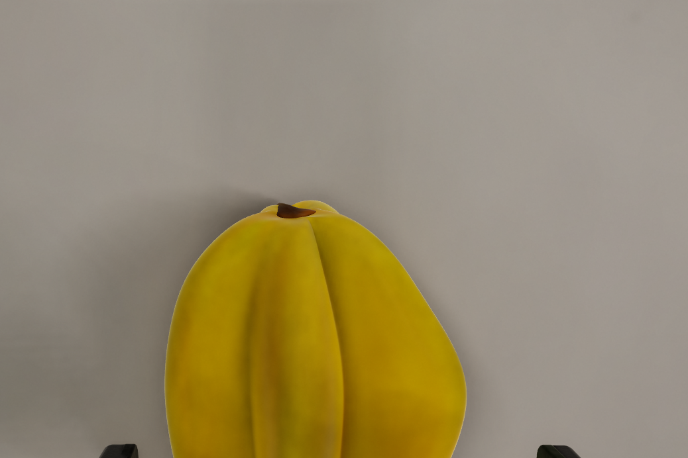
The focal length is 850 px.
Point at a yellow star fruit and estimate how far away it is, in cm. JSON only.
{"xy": [297, 384], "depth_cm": 19.0}
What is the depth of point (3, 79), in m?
0.25
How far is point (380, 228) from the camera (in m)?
0.26
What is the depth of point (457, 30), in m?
0.24
